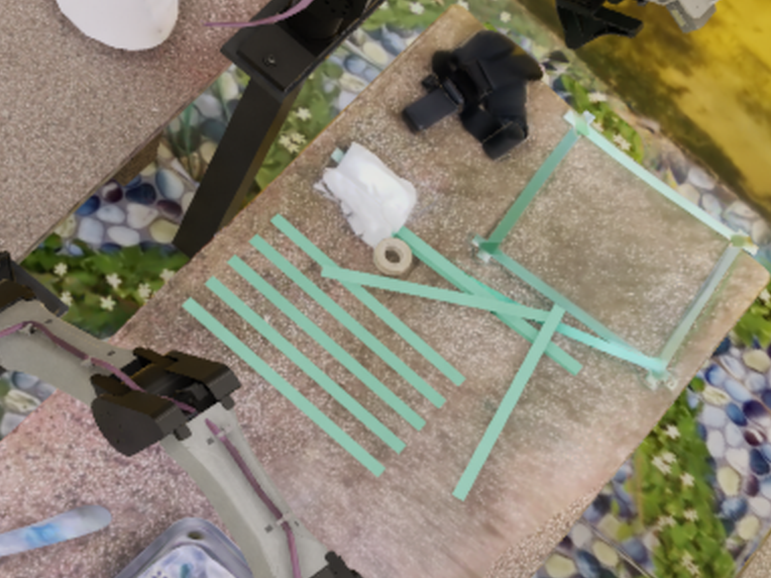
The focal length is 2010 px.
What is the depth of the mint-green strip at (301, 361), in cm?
227.6
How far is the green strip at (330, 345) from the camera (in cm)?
230.3
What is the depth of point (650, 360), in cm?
247.4
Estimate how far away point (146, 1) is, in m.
2.63
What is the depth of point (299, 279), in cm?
233.2
